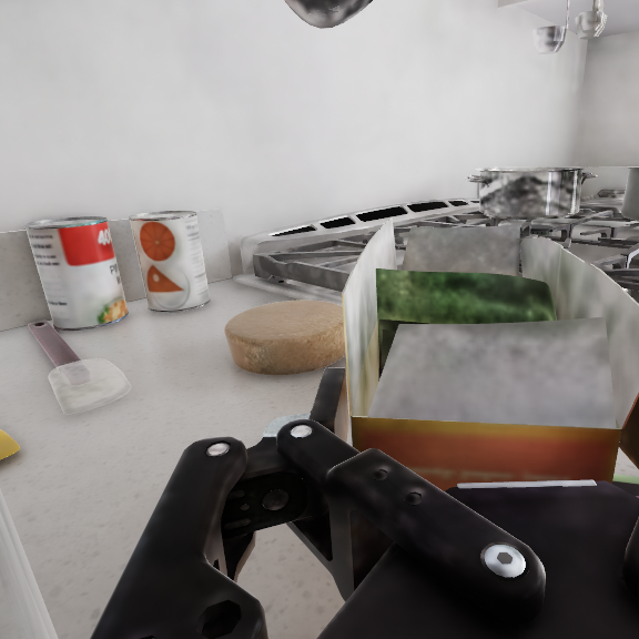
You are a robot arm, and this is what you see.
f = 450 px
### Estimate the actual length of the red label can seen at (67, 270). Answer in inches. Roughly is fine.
~5 inches.

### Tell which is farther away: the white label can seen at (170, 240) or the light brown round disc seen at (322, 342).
The white label can.

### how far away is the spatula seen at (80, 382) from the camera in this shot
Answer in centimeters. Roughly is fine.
~36 centimeters.

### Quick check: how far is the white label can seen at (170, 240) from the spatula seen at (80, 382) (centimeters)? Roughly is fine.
~21 centimeters.

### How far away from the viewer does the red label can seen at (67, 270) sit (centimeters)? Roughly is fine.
~47 centimeters.

